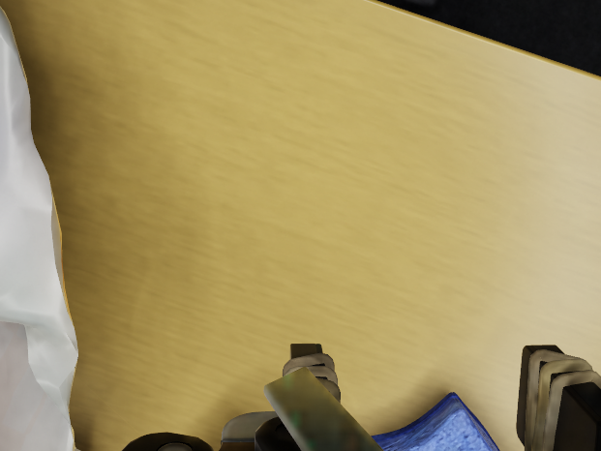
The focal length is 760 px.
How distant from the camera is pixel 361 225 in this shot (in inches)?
15.28

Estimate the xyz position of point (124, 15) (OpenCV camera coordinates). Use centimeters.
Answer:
(-8.5, -10.1, 36.8)

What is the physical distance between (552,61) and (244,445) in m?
0.305

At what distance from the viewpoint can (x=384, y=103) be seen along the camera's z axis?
1.238 feet

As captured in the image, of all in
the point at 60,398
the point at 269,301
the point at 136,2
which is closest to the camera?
the point at 60,398

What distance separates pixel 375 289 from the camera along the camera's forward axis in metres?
0.394

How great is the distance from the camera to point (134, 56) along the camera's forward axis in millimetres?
371

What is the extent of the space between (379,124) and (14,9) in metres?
0.186

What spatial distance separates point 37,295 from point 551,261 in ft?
0.822

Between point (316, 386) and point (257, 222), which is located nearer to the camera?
point (316, 386)

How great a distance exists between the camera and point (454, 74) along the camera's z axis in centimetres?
37.5

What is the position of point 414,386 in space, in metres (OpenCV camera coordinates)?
(0.060, 0.085, 0.404)

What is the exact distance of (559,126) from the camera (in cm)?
38.1

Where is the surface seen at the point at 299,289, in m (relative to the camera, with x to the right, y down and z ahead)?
(-0.001, 0.033, 0.394)

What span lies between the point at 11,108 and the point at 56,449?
0.519 ft

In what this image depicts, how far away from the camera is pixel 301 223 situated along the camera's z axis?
0.387 meters

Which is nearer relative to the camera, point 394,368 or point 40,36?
point 40,36

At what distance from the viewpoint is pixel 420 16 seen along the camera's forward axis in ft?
1.216

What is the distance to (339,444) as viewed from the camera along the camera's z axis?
100mm

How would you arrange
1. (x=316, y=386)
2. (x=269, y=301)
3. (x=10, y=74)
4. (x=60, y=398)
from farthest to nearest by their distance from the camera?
(x=269, y=301) > (x=60, y=398) > (x=10, y=74) > (x=316, y=386)

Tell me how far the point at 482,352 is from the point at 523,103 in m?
0.129

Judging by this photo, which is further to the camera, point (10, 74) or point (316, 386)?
point (10, 74)

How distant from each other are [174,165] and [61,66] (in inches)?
2.87
